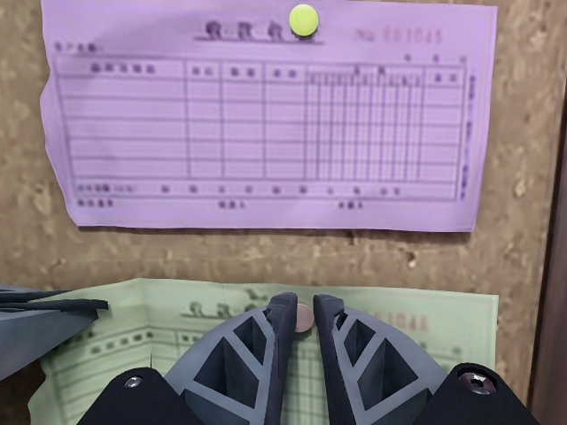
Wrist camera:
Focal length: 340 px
Prompt: Please report the distance between the fingertips and the yellow-green push pin near (304, 20).
Response: Approx. 10.7 cm.

Prompt: Is the purple paper receipt near (356, 111) beyond where the jaws end up after a 4.6 cm advance along their pointing direction? Write 1 for yes and 0 for no.
Response: 0

Prompt: What's the planar correction from the current tool axis to the purple paper receipt near (356, 111)?
Response: Right by 2.3 cm, up by 7.2 cm.

